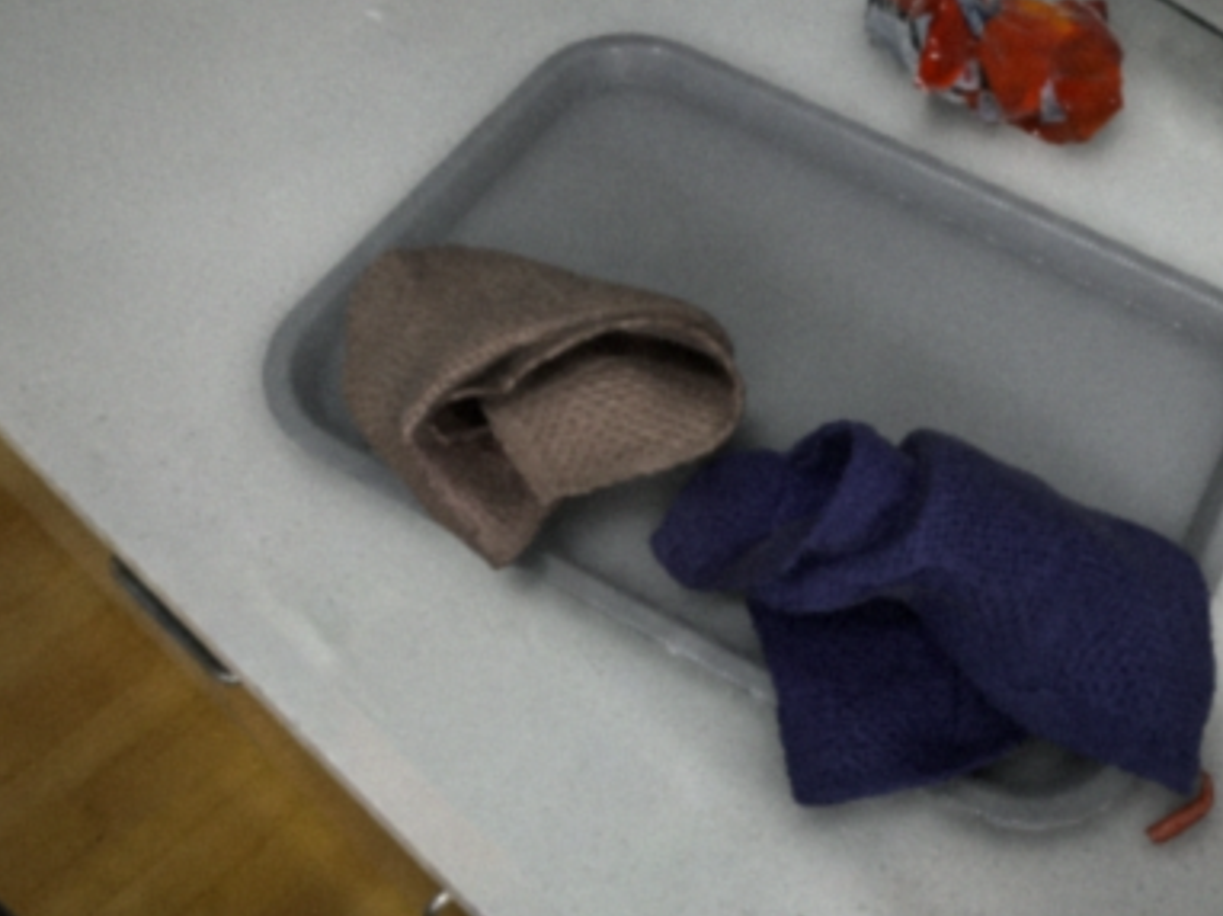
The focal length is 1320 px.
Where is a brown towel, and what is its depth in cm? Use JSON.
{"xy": [574, 411], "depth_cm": 52.5}
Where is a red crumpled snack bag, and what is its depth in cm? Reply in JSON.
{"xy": [997, 49], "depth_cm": 68.1}
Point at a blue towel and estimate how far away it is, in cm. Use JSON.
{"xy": [997, 600], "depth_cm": 48.8}
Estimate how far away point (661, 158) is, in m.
0.68
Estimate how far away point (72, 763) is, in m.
1.34
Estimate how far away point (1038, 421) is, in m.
0.62
